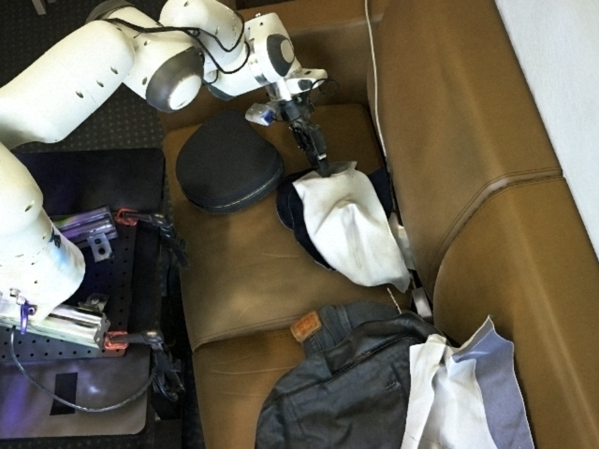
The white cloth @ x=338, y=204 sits 1.86 m from the camera.
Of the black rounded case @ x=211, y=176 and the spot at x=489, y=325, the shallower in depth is the spot at x=489, y=325.
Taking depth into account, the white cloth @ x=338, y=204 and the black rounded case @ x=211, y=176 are 0.30 m apart.
